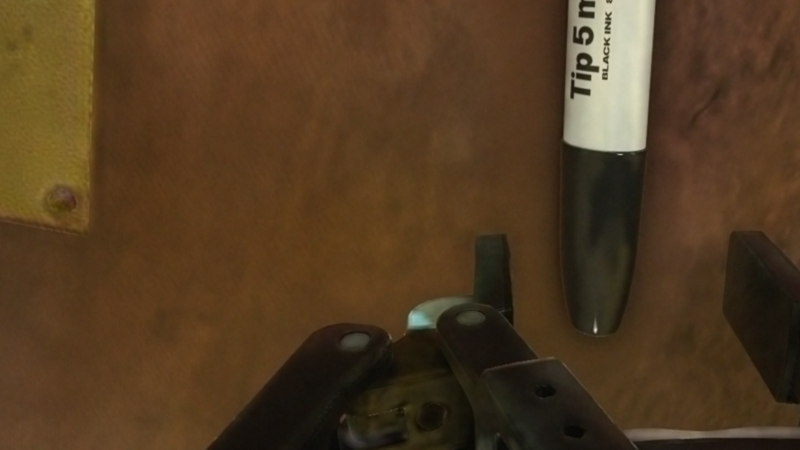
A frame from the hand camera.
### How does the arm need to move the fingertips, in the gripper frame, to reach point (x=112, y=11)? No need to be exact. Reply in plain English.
You'd move 0.12 m to the left, 0.06 m up and 0.03 m forward.

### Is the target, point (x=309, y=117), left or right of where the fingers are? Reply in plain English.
Left.

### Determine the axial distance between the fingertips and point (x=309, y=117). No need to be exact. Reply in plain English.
Close to 0.03 m.

